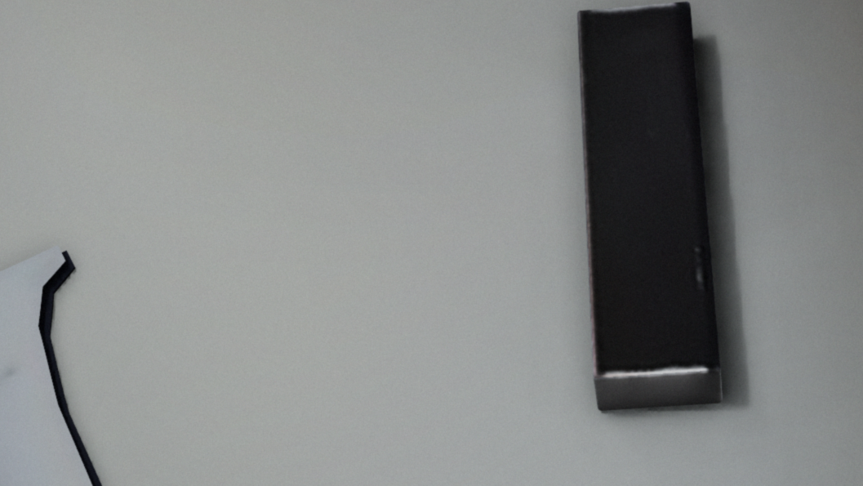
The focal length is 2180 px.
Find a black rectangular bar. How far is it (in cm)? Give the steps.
Pixel: (627, 146)
Edge pixels: (585, 210), (706, 202)
Apparent size = sqrt((706 - 585)^2 + (210 - 202)^2) = 121 px
Actual size: about 4.1 cm
Distance = focal length * actual size / apparent size = 2180 * 4.1 / 121 = 73.9 cm
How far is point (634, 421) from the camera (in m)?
0.719
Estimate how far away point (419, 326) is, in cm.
75.3
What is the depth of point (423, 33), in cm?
82.9
